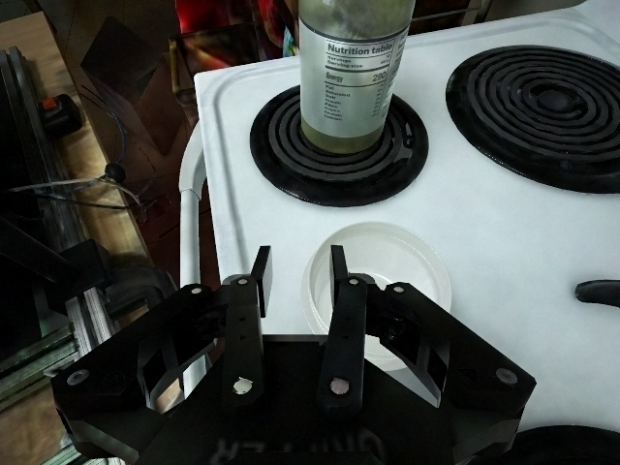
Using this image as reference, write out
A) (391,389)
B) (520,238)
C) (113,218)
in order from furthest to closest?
1. (113,218)
2. (520,238)
3. (391,389)

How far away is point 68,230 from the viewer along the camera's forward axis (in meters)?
0.44

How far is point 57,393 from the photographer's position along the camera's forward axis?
0.08 m

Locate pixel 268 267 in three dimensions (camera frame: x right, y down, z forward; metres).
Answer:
(-0.021, 0.018, 0.164)

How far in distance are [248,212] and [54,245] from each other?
0.32 metres

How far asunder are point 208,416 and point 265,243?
203 millimetres

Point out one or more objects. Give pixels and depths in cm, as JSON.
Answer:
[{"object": "dark rectangular container", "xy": [160, 120], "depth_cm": 144.1}, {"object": "jar", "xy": [347, 93], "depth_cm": 25.2}]

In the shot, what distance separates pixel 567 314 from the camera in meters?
0.24

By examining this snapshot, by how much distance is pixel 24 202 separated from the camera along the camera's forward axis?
0.51 meters

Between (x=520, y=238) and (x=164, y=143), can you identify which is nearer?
(x=520, y=238)

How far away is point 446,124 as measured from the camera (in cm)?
35.2

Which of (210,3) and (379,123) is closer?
(379,123)

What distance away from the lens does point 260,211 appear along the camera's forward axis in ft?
0.97

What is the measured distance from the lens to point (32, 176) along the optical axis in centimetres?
49.0

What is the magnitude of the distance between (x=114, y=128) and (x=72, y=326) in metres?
1.60

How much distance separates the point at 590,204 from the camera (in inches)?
11.65

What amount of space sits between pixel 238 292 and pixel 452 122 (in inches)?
12.97

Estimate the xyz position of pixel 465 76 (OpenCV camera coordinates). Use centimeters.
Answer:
(19.3, -19.4, 39.2)
